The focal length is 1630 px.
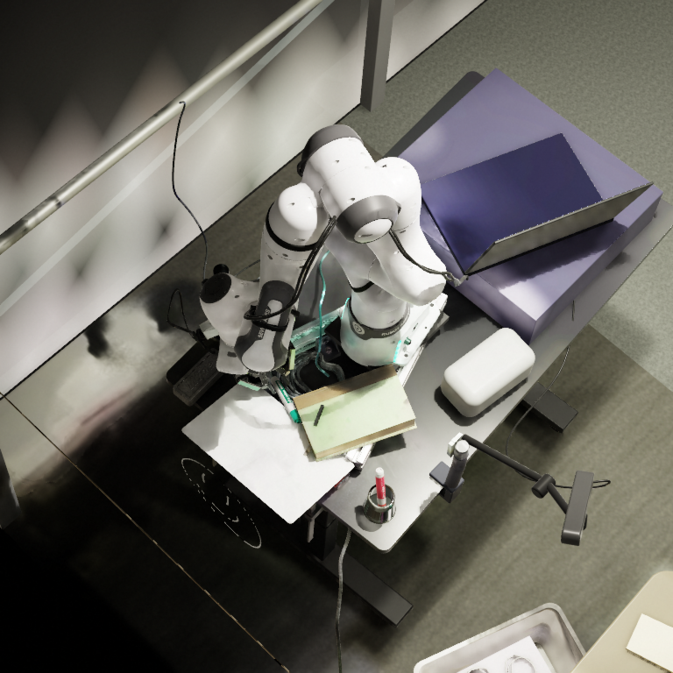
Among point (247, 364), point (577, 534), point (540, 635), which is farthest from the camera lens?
point (540, 635)

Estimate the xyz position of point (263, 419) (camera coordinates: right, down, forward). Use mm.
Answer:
(-149, 168, 3315)

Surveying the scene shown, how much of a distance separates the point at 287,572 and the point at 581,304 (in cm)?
117.0

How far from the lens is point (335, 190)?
2.751 m

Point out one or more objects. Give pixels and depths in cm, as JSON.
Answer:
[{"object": "paper", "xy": [643, 639], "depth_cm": 336.5}, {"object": "laptop", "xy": [492, 206], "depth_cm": 346.8}, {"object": "green book", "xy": [385, 397], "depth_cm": 330.2}, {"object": "white board", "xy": [267, 434], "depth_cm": 329.5}, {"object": "white case", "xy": [495, 355], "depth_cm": 334.6}]

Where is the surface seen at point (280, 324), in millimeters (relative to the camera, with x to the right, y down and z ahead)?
(-101, -21, 2948)

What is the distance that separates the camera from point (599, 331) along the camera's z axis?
4.589 metres

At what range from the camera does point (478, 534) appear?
168.76 inches

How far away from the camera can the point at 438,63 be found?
5010 mm

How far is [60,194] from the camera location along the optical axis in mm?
3653

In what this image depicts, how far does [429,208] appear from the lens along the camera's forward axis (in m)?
3.459

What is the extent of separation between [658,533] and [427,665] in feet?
2.615

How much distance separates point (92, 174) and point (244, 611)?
1.210 meters

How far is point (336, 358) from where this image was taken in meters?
3.436

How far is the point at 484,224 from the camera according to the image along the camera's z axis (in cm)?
344.6

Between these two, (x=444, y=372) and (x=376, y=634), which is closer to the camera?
(x=444, y=372)

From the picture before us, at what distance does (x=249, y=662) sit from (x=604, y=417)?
3.875 feet

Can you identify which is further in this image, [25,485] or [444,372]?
[25,485]
